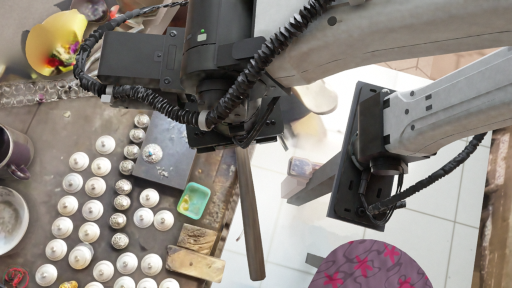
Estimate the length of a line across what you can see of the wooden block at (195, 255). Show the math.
Real span ≈ 6.4 cm
Edges: (191, 275), (203, 228)
Span in pixels = √((203 − 191)² + (275 − 228)²) = 49 px
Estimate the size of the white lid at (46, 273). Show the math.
Real span ≈ 2.8 cm
Edges: (46, 264), (46, 286)
Span in pixels = 286 − 264 = 22 px
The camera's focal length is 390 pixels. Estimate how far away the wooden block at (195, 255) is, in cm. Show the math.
Distance from the camera = focal length × real span ÷ span in pixels = 390 × 6.4 ÷ 49 = 50.9 cm
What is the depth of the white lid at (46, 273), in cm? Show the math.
Distance from the camera = focal length × real span ÷ span in pixels = 390 × 2.8 ÷ 22 = 49.6 cm
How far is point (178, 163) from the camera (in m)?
0.54
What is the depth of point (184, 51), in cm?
24.2
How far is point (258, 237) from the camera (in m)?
0.53
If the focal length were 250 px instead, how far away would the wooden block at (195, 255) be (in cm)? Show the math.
Distance from the camera = focal length × real span ÷ span in pixels = 250 × 6.4 ÷ 49 = 32.7 cm
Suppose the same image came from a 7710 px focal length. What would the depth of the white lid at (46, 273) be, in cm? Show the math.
Distance from the camera = focal length × real span ÷ span in pixels = 7710 × 2.8 ÷ 22 = 981.3 cm
